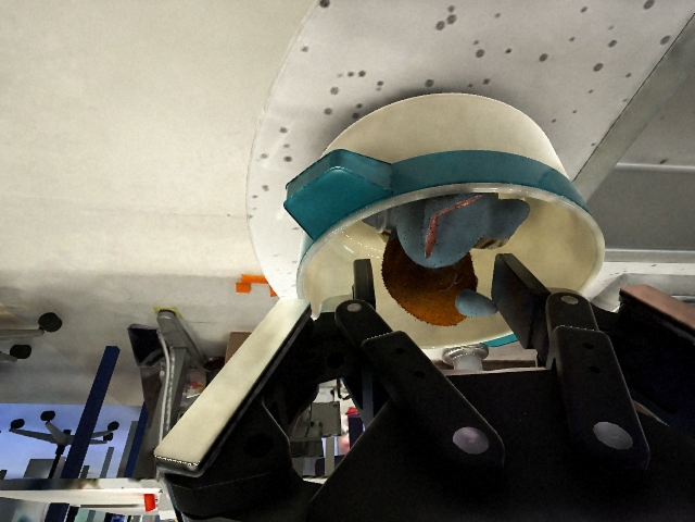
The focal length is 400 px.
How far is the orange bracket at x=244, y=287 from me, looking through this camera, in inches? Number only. 51.2
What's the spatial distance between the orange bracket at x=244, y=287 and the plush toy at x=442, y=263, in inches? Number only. 48.2
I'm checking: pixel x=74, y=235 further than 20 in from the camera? Yes
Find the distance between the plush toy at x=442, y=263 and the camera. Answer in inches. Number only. 5.4
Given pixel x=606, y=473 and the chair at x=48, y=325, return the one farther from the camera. chair at x=48, y=325
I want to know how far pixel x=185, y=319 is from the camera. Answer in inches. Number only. 60.7
